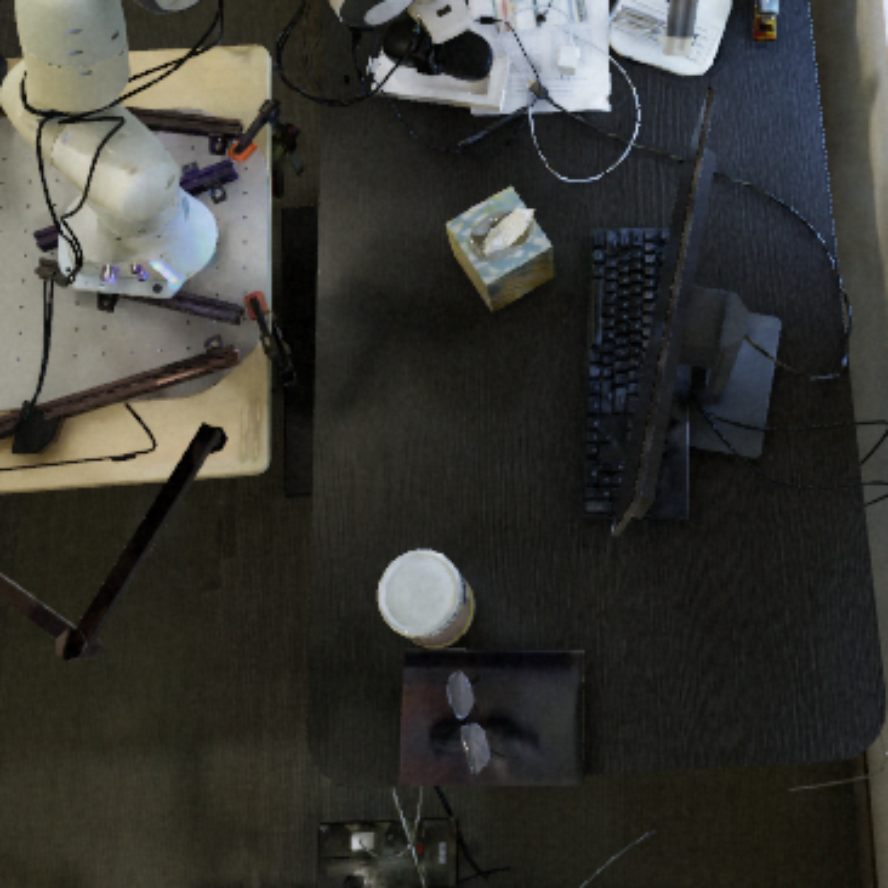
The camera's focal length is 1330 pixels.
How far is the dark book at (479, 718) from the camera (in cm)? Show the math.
True size ≈ 24.3 cm
Opposite edges: (400, 718), (584, 718)
Apparent size = 584 − 400 = 184 px
Distance = focal length × true size ÷ apparent size = 1330 × 24.3 ÷ 184 = 175.6 cm
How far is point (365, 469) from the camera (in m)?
1.92
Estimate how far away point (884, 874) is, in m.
2.28
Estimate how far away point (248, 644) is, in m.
2.53
